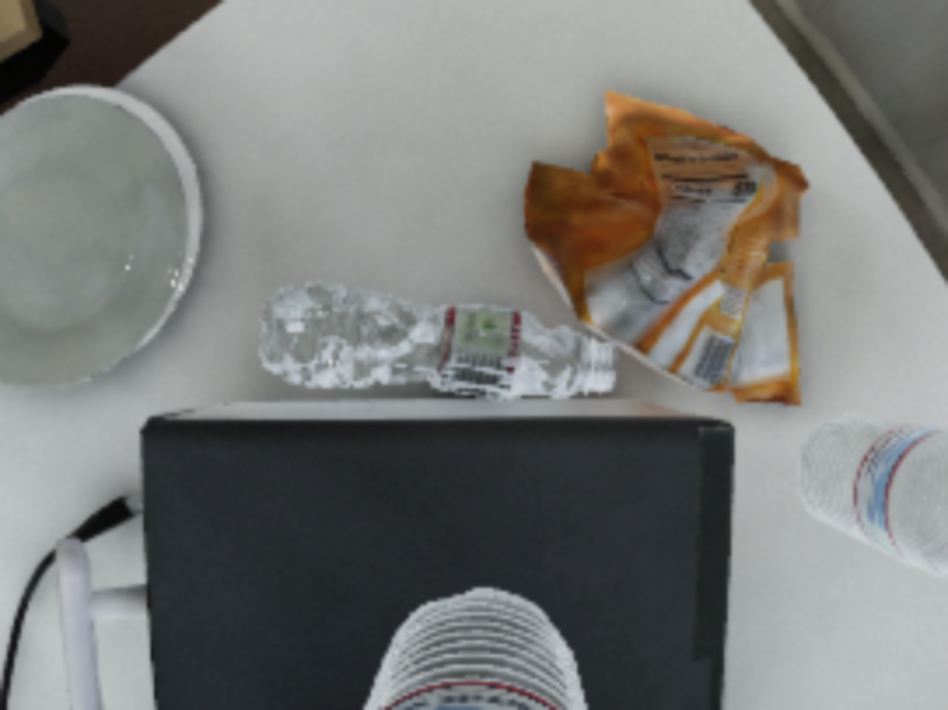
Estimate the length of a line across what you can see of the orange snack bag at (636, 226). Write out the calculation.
True span: about 15.3 cm
Edge pixels: (528, 182), (793, 291)
Apparent span = sqrt((793 - 528)^2 + (291 - 182)^2) = 287 px
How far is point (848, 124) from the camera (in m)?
1.198
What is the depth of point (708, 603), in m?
0.305
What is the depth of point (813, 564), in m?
0.511
